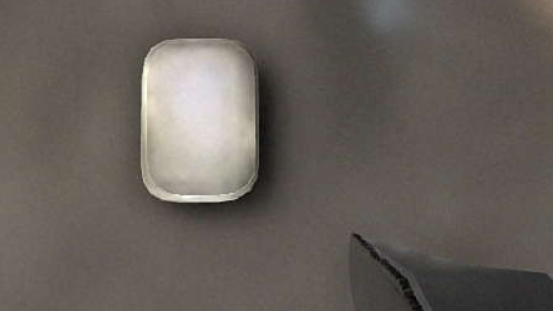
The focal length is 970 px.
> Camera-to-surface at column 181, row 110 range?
The range from the camera to the surface at column 181, row 110 is 140 millimetres.
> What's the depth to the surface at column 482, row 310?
In camera coordinates, the surface at column 482, row 310 has a depth of 69 millimetres.
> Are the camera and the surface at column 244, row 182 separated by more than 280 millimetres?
nope
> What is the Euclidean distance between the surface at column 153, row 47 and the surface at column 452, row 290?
The Euclidean distance from the surface at column 153, row 47 to the surface at column 452, row 290 measures 80 millimetres.
